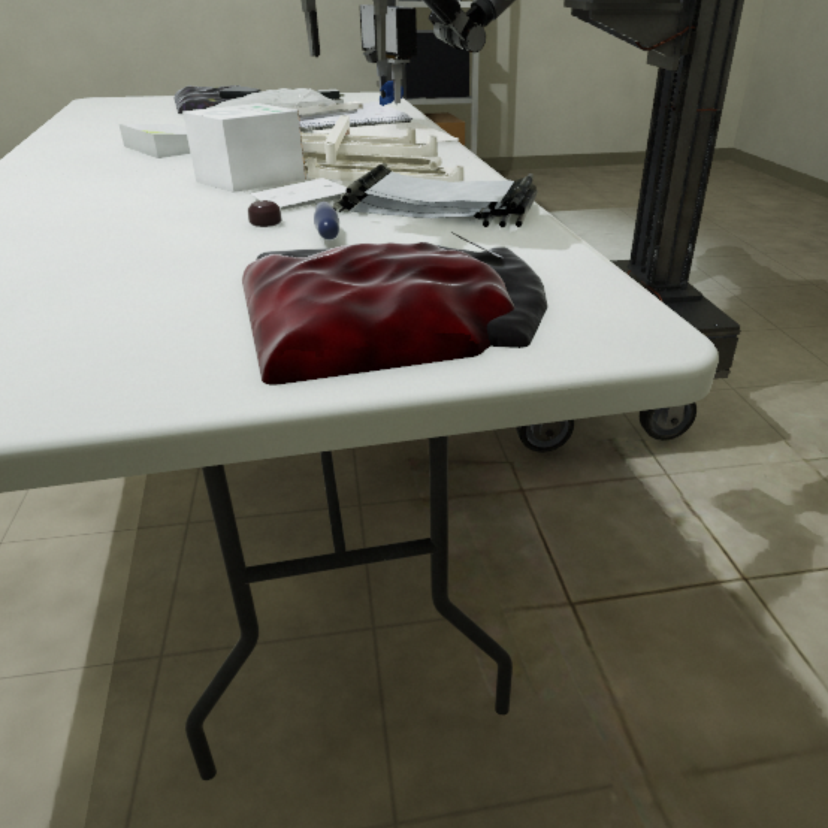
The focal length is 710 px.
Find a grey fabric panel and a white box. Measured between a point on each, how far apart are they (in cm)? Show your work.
Grey fabric panel: pixel (420, 186), depth ≈ 109.7 cm
White box: pixel (247, 156), depth ≈ 111.8 cm
Difference across the image ≈ 27.9 cm
Depth difference = 111.8 − 109.7 = 2.1 cm
Distance = √(difference across the image² + depth difference²) = √(27.9² + 2.1²) = 28.0 cm
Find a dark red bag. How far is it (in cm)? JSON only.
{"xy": [374, 304], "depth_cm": 68.1}
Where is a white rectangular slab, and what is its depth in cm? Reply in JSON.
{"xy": [286, 199], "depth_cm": 106.6}
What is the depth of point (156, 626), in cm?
139.9
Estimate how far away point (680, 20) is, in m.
1.474
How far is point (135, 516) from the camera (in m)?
1.678
